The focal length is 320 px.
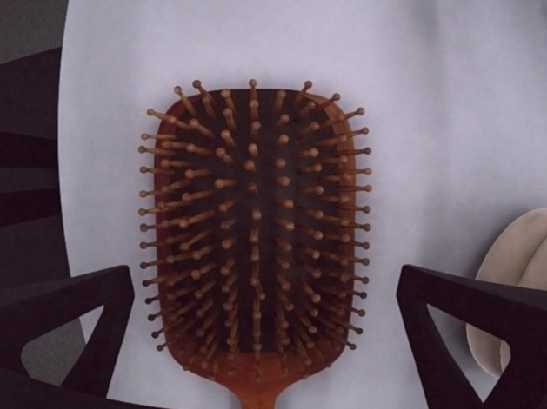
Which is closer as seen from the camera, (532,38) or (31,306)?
(31,306)

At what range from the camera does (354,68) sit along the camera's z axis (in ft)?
0.455

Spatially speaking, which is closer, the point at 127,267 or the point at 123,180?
the point at 127,267

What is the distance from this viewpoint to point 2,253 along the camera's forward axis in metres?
0.589

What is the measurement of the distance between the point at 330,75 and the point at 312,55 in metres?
0.012

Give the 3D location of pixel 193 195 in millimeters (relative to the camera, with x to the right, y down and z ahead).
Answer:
(-26, -3, 102)

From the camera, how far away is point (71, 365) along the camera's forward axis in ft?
2.887

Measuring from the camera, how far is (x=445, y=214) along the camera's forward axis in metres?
0.147

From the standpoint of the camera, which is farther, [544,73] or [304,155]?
[544,73]

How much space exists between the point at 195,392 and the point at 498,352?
0.159 metres

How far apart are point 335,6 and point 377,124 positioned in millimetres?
63

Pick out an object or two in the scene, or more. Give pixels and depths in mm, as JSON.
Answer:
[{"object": "brown wooden hairbrush", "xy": [281, 171], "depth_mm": 115}]

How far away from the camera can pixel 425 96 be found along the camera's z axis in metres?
0.141

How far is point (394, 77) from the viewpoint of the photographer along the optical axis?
0.140m

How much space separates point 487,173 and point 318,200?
0.104m

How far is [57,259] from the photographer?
0.597 meters

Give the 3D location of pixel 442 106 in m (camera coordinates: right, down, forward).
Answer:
(0.086, -0.049, 0.142)

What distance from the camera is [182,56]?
13.4 centimetres
